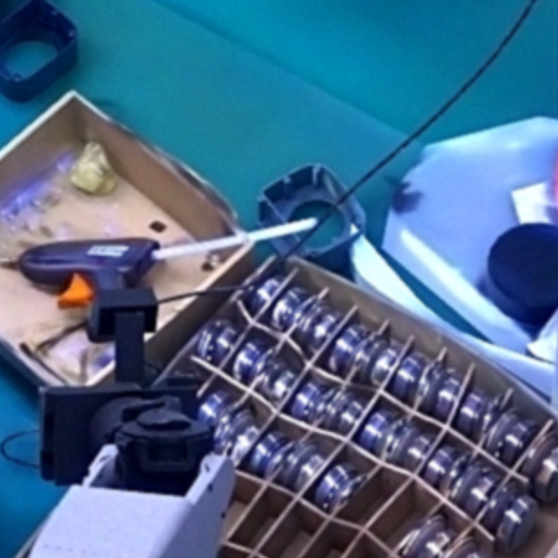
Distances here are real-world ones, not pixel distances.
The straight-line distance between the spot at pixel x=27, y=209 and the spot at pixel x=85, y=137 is 8 centimetres.
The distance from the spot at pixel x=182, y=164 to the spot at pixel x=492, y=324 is 28 centimetres.
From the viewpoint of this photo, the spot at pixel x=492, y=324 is 285 centimetres away.
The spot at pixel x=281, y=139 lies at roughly 295 centimetres from the camera.
